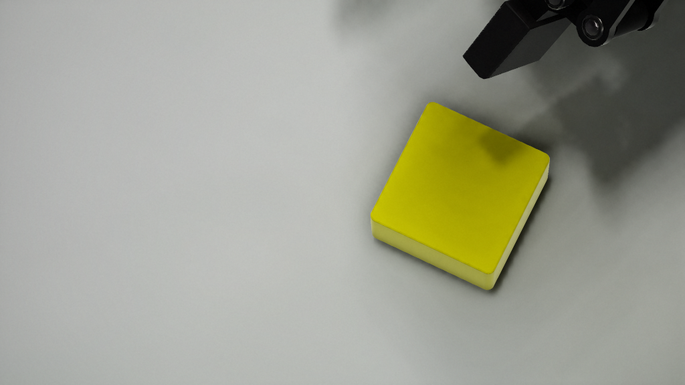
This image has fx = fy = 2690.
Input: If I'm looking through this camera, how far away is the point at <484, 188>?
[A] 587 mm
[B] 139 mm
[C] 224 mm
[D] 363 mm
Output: A
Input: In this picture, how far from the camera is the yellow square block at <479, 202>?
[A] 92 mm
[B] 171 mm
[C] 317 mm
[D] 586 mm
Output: D
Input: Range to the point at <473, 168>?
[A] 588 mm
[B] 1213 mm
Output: A
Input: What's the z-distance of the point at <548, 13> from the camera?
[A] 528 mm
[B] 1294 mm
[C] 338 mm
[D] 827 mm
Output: A
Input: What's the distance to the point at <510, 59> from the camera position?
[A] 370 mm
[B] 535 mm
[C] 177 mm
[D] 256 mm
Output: B
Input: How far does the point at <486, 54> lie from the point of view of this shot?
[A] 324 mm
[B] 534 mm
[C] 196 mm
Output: B
